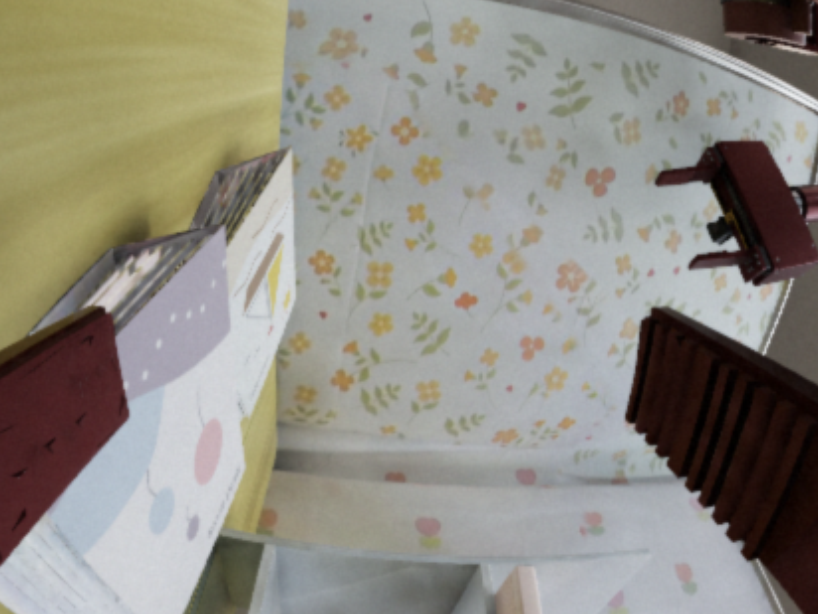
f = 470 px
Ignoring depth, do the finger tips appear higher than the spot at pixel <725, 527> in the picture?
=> Yes.
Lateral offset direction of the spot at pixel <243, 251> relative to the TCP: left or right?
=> Left.
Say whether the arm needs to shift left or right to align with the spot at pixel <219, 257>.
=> Left.
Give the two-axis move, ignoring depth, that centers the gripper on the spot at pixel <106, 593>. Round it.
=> 10 centimetres left, 12 centimetres down.
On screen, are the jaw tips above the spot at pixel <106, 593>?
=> Yes.
